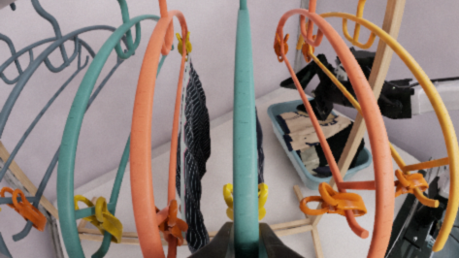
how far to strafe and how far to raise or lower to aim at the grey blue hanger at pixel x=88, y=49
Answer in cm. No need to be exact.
Shift 29 centimetres left and 5 centimetres up.
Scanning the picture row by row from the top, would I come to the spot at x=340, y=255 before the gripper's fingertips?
No.
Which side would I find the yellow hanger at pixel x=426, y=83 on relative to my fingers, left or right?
Right, I think.
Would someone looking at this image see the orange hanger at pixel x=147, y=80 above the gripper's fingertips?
Yes.
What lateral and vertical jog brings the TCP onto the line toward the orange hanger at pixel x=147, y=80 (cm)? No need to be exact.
Roughly 5 centimetres left and 6 centimetres up.
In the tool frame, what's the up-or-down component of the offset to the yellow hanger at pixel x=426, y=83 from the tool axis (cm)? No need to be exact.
Shift 6 centimetres up to line up.
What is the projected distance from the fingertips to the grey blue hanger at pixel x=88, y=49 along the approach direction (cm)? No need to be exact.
Roughly 28 centimetres.
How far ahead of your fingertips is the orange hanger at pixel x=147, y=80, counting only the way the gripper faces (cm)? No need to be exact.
About 4 centimetres, forward only.
